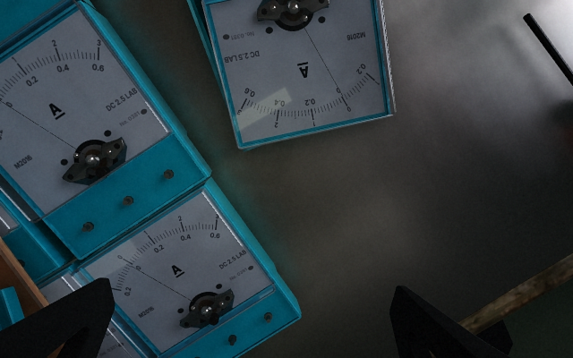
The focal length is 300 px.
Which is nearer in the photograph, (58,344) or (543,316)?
(58,344)

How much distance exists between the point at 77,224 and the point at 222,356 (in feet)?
0.42

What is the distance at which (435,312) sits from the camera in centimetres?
8.8

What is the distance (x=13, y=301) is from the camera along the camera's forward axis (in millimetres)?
167

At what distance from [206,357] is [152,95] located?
0.17 m

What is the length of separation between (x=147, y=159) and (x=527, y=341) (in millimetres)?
1606

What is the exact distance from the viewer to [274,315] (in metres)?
0.21

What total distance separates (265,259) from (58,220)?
128mm

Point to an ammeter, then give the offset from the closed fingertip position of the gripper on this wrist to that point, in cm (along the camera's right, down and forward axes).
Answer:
[74, 136], offset (-10.3, -6.4, 5.4)

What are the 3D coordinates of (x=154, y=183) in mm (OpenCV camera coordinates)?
(-79, 2, 180)

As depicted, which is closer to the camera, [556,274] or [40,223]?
[40,223]

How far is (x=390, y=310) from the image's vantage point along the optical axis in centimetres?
11.2

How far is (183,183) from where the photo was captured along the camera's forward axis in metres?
0.18

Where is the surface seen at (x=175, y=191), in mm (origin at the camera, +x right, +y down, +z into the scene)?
(-67, 8, 182)

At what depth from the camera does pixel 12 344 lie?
2.56 inches

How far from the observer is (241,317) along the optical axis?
0.20 meters

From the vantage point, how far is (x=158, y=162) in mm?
178
